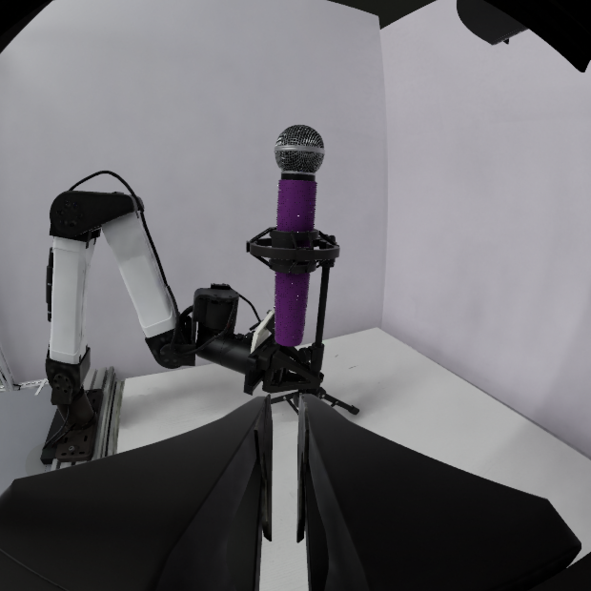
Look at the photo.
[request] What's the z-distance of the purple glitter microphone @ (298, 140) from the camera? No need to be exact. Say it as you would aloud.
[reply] Twenty-six centimetres.
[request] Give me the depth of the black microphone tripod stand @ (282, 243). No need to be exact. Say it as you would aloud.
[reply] Twenty-nine centimetres.
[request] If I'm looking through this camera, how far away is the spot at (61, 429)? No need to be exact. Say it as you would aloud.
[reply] Thirty-seven centimetres.
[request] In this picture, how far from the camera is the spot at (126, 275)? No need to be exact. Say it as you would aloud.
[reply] Thirty-eight centimetres.
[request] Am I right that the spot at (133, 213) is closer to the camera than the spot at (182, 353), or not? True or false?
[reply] True.
